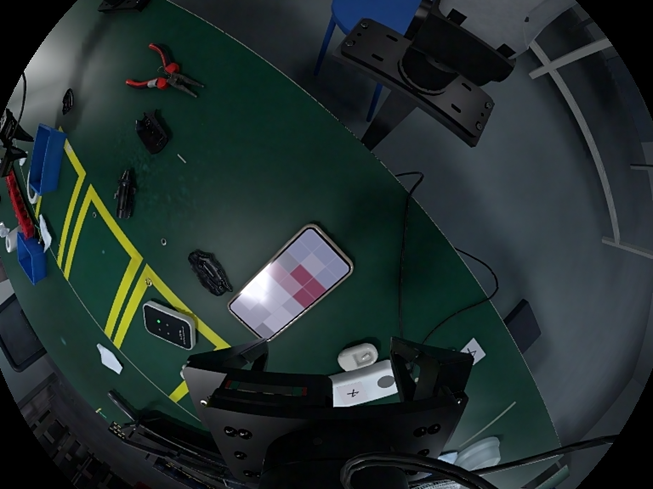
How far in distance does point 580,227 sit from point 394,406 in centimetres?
195.6

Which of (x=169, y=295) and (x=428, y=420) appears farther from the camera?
(x=169, y=295)

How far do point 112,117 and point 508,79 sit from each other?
1627 millimetres

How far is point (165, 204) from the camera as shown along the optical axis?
0.28 metres

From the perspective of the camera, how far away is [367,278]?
0.30m

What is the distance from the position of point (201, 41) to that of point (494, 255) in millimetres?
1377

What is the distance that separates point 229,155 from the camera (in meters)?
0.27

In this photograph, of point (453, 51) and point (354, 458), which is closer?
point (354, 458)

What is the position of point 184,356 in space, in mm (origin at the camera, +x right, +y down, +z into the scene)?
(-250, 196, 339)

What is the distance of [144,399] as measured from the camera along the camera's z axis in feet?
1.25

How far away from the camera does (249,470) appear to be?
75 millimetres

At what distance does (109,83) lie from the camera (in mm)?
234

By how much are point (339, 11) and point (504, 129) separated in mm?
998

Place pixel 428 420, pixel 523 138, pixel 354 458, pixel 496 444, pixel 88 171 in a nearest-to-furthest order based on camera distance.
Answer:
1. pixel 354 458
2. pixel 428 420
3. pixel 88 171
4. pixel 496 444
5. pixel 523 138

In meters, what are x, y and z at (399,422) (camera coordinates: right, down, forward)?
(0.027, 0.066, 0.069)

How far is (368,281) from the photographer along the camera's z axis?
302 mm

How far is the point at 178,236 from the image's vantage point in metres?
0.29
